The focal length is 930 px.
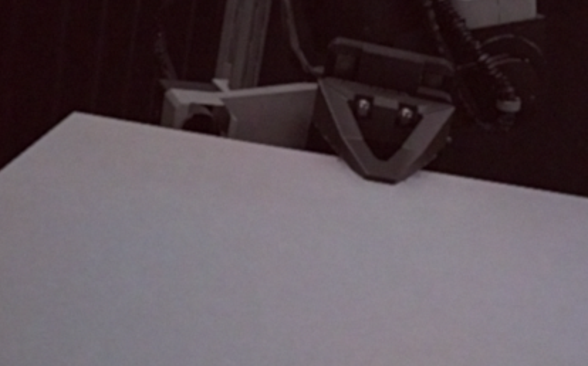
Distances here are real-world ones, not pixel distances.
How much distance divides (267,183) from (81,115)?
106 millimetres

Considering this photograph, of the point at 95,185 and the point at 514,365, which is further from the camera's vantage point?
the point at 95,185

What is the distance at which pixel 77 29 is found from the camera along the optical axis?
73.01 inches

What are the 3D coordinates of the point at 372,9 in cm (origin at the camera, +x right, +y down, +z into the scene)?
(4.4, -9.8, 52.3)

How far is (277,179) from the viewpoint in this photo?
1.218 ft

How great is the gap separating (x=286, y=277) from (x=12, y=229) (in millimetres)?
77

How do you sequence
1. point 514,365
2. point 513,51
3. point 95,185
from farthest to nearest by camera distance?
point 513,51
point 95,185
point 514,365

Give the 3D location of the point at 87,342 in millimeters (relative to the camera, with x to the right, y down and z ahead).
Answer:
(-45, 35, 205)

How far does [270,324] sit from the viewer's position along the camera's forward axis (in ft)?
0.76

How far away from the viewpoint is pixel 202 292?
0.800ft

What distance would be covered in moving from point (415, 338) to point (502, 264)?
0.277 feet

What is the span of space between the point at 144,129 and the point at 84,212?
0.13 meters

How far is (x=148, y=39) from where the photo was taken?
2.14 meters

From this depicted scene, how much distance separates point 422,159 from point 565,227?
0.256ft

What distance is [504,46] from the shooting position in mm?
535

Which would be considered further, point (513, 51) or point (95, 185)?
point (513, 51)

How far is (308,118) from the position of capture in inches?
19.21

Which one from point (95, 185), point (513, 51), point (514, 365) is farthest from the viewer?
point (513, 51)

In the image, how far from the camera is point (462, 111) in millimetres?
535

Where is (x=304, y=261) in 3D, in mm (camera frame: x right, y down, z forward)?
(3, 24, 281)

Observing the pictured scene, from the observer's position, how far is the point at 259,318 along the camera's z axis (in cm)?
23.4

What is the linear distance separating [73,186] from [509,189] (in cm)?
20.5
